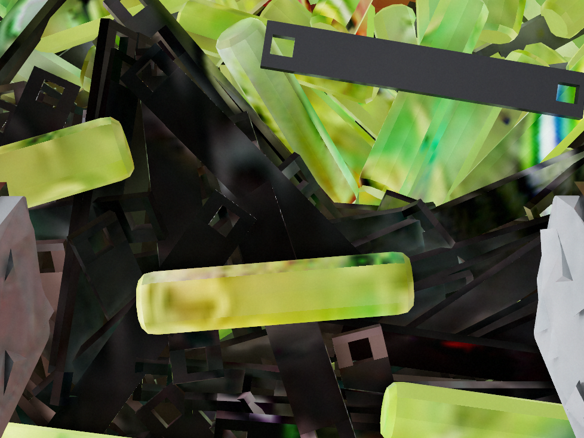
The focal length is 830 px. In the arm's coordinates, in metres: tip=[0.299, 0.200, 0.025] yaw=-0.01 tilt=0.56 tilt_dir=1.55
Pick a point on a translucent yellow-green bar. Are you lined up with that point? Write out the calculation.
Translucent yellow-green bar: at (353, 288)
Where the gripper would land: (294, 275)
Gap right in the picture ≈ 0.008 m
Gap up in the picture ≈ -0.002 m
Picture right, in the arm's axes = (cos(yaw), sin(yaw)) = (cos(-0.01), sin(-0.01)) = (1.000, -0.010)
Picture up, in the arm's axes = (-sin(yaw), cos(yaw)) = (0.010, 1.000)
Move = gap right * picture right + gap up * picture up = 0.008 * (1.000, -0.010) + (-0.002) * (0.010, 1.000) = (0.008, -0.002) m
Target = tip + move = (0.299, 0.200) + (0.008, -0.002) = (0.307, 0.198) m
Distance to move = sqrt(0.008^2 + (-0.002)^2) = 0.008 m
Lined up (within 0.02 m)? 0.008 < 0.02, so yes
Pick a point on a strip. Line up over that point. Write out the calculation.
Strip: at (424, 70)
Where the gripper would land: (294, 275)
Gap right in the picture ≈ 0.021 m
Gap up in the picture ≈ 0.033 m
Picture right, in the arm's axes = (cos(yaw), sin(yaw)) = (cos(-0.01), sin(-0.01)) = (1.000, -0.010)
Picture up, in the arm's axes = (-sin(yaw), cos(yaw)) = (0.010, 1.000)
Move = gap right * picture right + gap up * picture up = 0.021 * (1.000, -0.010) + 0.033 * (0.010, 1.000) = (0.021, 0.033) m
Target = tip + move = (0.299, 0.200) + (0.021, 0.033) = (0.320, 0.233) m
Distance to move = sqrt(0.021^2 + 0.033^2) = 0.039 m
Lined up to begin with (within 0.02 m)? 0.039 >= 0.02, so no
